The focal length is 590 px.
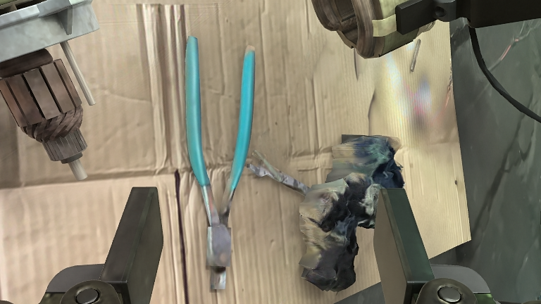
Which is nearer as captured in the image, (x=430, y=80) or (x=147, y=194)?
(x=147, y=194)

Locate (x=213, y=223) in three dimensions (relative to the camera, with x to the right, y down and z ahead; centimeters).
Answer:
(-5.4, 6.8, 56.2)

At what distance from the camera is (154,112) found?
1.717ft

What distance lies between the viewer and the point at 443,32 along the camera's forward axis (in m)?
1.05

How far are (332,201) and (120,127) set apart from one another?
267 millimetres

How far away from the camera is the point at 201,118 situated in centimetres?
55.8

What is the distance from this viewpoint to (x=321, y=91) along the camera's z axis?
2.413 feet

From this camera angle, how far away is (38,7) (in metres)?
0.32

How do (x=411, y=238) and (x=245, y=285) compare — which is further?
(x=245, y=285)

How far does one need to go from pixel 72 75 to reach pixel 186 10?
0.478 feet

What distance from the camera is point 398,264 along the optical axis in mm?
140

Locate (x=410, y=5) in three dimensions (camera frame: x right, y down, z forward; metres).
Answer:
(0.098, -0.103, 0.418)

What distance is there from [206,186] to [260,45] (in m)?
0.18

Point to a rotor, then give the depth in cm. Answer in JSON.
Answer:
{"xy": [46, 120], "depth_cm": 36.7}

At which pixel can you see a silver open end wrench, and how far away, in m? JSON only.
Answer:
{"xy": [299, 187], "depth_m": 0.676}

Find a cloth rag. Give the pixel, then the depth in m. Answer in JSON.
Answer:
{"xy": [334, 198], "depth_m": 0.664}

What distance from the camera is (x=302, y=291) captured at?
677 millimetres

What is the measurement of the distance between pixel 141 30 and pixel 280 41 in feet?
0.66

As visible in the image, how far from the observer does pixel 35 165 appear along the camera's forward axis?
1.419 ft

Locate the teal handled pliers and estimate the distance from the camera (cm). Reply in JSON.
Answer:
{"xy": [217, 241], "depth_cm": 56.1}

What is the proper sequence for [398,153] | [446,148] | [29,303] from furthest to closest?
[446,148] > [398,153] > [29,303]
